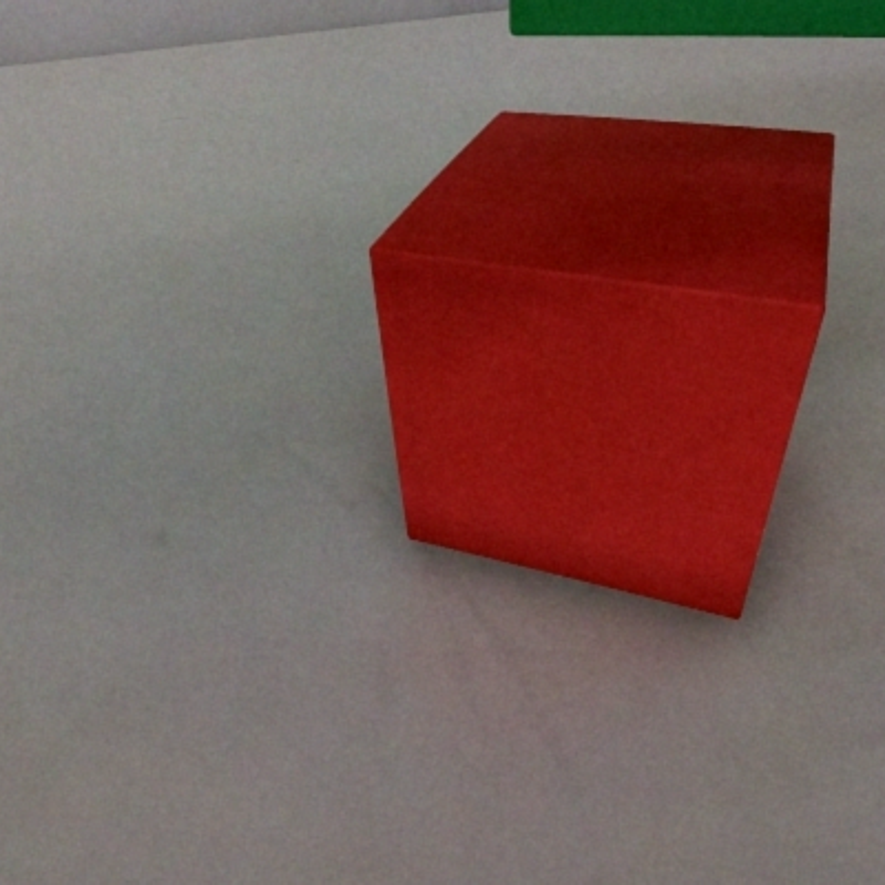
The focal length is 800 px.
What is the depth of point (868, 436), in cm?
13.9
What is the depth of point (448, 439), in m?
0.109
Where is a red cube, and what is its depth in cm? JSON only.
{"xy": [558, 348], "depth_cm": 9.3}
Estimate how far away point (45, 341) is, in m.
0.181
